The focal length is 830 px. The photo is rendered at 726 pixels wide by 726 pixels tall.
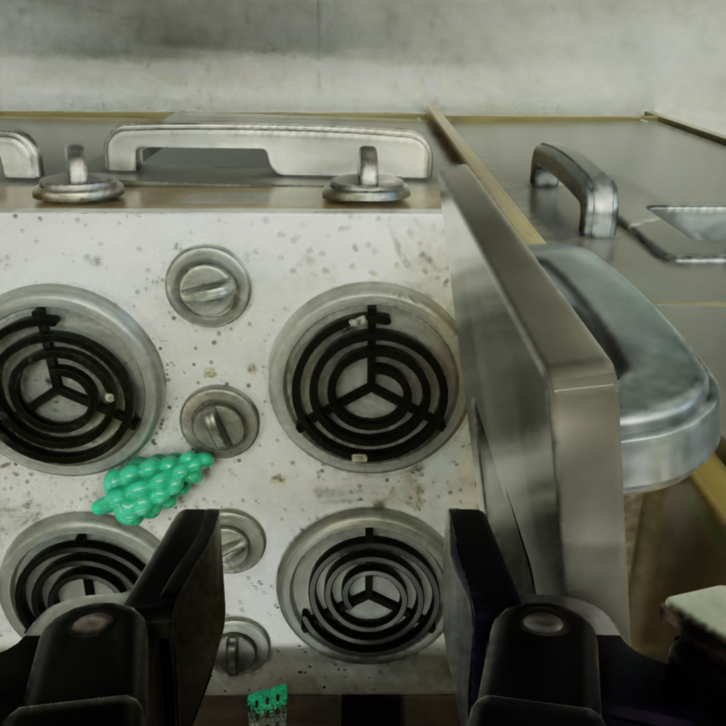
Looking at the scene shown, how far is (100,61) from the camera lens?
3.295 feet

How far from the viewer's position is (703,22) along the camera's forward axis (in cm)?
99.3

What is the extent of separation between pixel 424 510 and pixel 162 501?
18.1cm

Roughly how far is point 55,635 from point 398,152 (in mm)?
563

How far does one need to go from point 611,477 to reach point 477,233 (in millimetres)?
76

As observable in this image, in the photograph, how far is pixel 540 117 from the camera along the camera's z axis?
982 mm

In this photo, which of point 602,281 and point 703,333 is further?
point 703,333

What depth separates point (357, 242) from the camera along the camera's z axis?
1.685ft

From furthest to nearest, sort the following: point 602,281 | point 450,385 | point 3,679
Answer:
1. point 450,385
2. point 602,281
3. point 3,679

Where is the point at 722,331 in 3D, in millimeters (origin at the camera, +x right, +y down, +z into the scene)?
(132, -12, 306)

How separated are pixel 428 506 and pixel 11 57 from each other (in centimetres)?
78.1

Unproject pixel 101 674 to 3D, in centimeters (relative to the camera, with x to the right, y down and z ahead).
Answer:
(-2.7, 3.2, 8.5)

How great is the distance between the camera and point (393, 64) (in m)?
1.01

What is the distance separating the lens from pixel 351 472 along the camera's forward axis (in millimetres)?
566

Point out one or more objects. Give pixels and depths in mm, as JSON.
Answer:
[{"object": "oven knob", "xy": [368, 181], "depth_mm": 529}, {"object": "microwave door", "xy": [539, 396], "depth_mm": 114}, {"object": "hob knob", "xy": [202, 283], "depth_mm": 510}, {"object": "green bumpy toy", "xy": [136, 485], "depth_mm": 541}, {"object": "slotted spatula", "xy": [272, 703], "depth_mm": 565}]

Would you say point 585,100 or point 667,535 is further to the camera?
point 585,100

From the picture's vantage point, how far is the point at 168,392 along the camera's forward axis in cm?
55.2

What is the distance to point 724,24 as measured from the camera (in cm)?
99.4
